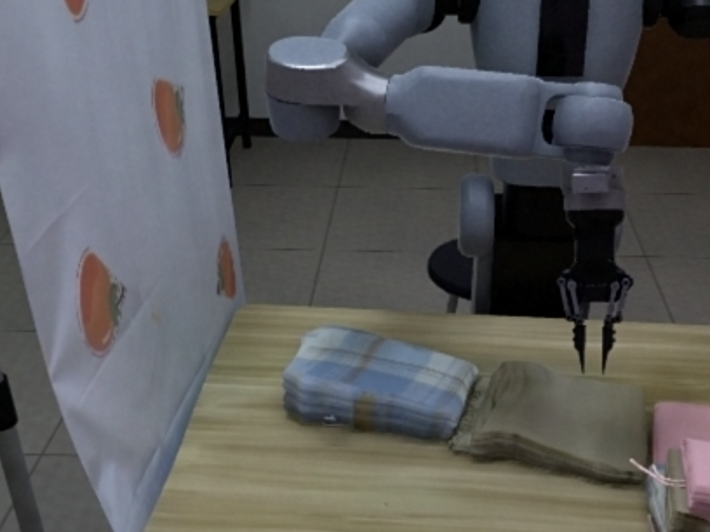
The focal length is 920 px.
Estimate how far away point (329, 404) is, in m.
1.292
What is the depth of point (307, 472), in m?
1.226
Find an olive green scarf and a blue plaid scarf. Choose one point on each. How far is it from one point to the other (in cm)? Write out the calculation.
Olive green scarf: at (547, 402), depth ≈ 130.8 cm
Blue plaid scarf: at (334, 379), depth ≈ 129.5 cm
Gap in the image plane ≈ 30.1 cm
Depth gap = 130.8 - 129.5 = 1.3 cm
Straight-line distance = sqrt(gap in the image plane^2 + depth gap^2) = sqrt(30.1^2 + 1.3^2) = 30.1 cm
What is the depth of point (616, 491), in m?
1.208
